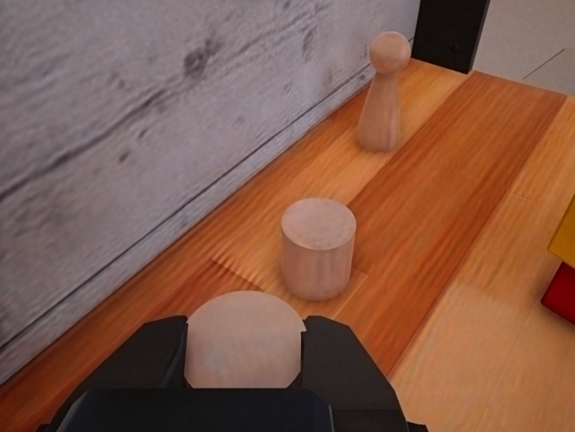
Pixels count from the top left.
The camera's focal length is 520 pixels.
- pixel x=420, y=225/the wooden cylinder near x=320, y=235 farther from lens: pixel x=420, y=225
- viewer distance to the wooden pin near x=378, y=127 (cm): 27
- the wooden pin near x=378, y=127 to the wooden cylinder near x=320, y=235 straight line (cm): 10
